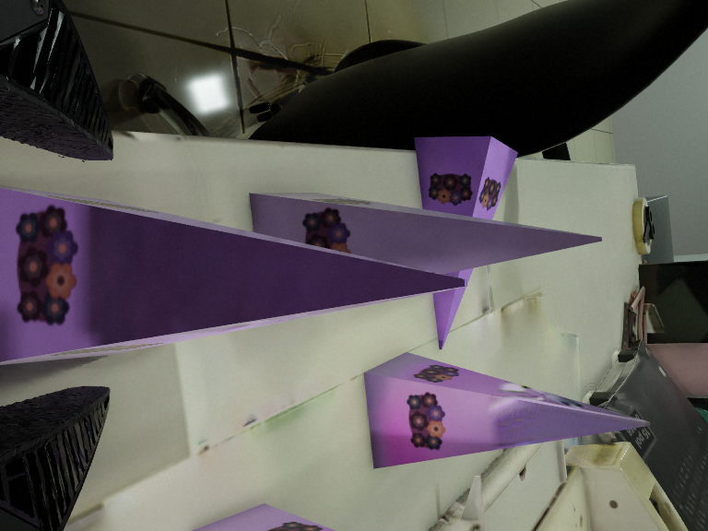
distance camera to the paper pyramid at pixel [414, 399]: 379 millimetres
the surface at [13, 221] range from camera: 189 millimetres
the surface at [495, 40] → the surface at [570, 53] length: 151 millimetres
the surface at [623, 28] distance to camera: 651 millimetres
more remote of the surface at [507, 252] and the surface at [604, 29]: the surface at [604, 29]
